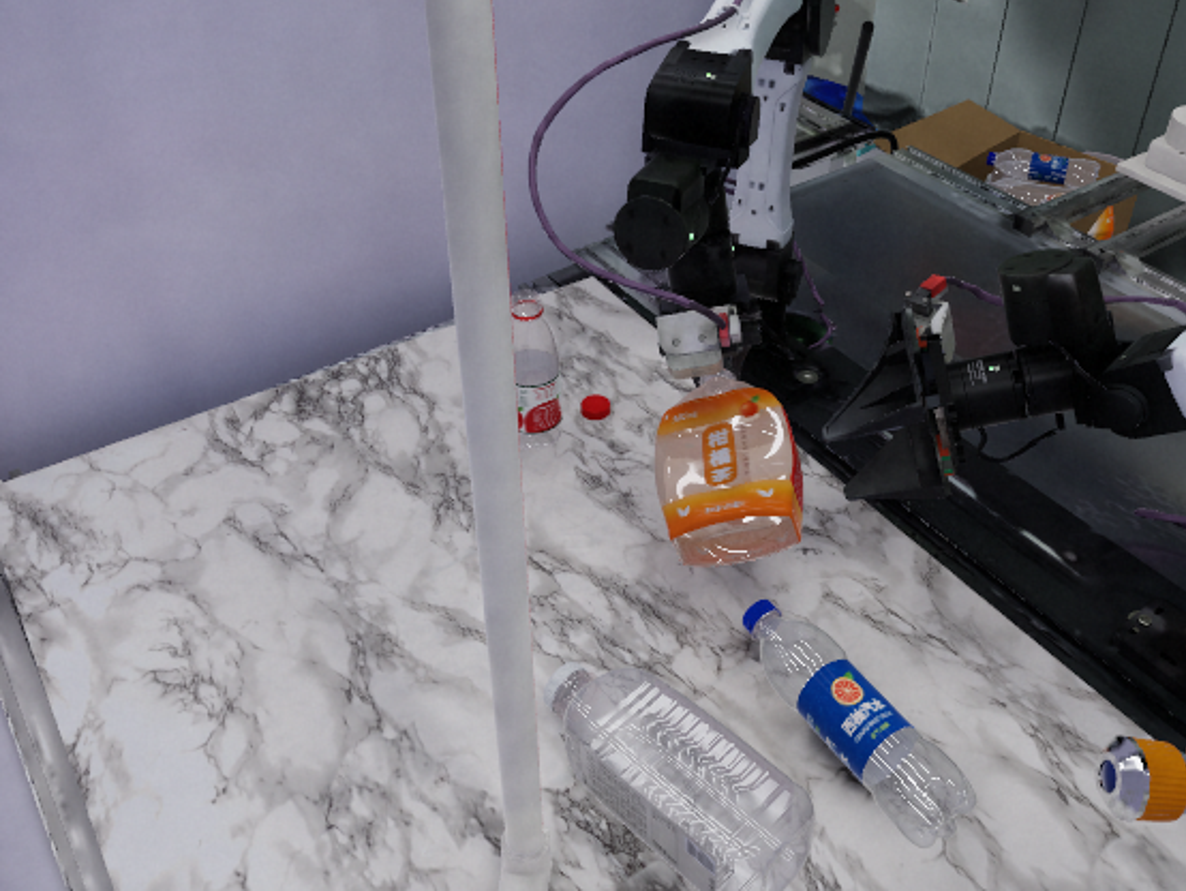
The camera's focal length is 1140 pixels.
Width-wise, the clear bottle at (868, 727) comes in at 6 cm.
From one end to the other, the clear bottle at (868, 727) is roughly 22 cm.
Looking through the camera, the clear bottle at (868, 727) is about 84 cm away.
